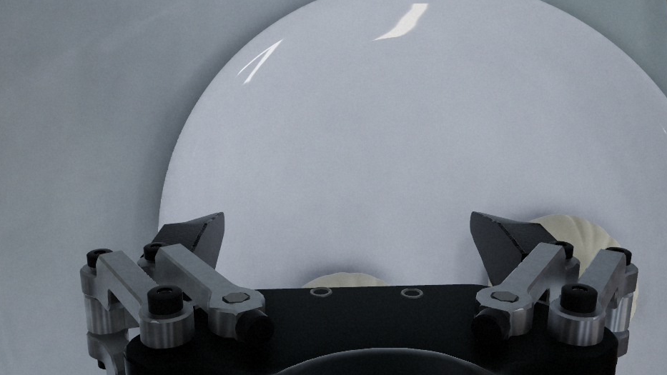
- point (592,201) z-depth: 390 millimetres
- point (510,106) depth value: 408 millimetres
- range to point (283,141): 398 millimetres
- point (201,183) range from camera: 378 millimetres
- distance point (55,151) to point (201,183): 99 millimetres
